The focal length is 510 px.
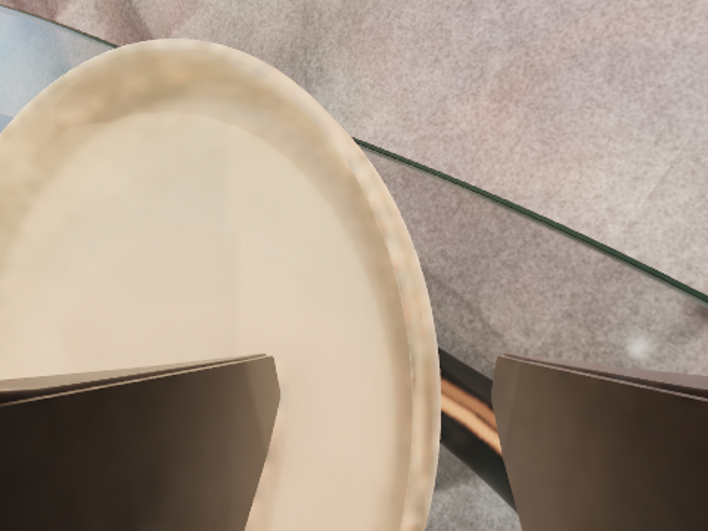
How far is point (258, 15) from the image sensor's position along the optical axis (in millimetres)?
676

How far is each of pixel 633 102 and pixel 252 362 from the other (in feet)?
1.588

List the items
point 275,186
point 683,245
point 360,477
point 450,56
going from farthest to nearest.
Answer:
point 450,56 → point 683,245 → point 275,186 → point 360,477

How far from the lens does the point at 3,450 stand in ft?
0.114

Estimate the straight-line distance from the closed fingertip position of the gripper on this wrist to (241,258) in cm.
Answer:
6.8

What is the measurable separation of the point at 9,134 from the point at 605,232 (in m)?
0.438

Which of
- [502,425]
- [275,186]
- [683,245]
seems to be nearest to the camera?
[502,425]

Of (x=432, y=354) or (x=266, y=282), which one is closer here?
(x=432, y=354)

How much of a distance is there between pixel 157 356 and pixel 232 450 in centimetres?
9.7

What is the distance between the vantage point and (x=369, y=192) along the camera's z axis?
0.111 m

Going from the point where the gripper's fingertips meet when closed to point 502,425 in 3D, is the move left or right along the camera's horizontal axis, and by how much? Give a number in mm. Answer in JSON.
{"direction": "right", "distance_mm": 20}

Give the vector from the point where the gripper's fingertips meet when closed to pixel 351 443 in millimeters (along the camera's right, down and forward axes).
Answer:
(-7, 24, 29)

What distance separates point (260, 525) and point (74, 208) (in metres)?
0.126

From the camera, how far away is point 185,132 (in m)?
0.166

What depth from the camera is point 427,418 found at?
3.99 inches

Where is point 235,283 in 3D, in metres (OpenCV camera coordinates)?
(-0.034, 0.005, 0.151)

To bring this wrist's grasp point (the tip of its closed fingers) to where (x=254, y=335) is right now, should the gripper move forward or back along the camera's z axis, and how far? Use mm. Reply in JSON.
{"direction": "forward", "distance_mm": 46}

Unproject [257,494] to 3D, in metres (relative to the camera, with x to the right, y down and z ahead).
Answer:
(-0.026, 0.062, 0.141)

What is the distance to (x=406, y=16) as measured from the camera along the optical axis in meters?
0.571

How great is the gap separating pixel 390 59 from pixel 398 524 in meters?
0.544

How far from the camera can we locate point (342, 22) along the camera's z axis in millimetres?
612

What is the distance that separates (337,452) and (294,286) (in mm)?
45

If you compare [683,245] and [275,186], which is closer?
[275,186]

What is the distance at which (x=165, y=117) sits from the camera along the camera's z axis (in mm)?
170

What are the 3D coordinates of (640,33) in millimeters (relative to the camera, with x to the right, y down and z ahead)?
(264, -214, 451)

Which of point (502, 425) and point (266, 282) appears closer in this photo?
point (502, 425)

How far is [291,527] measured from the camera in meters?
0.135
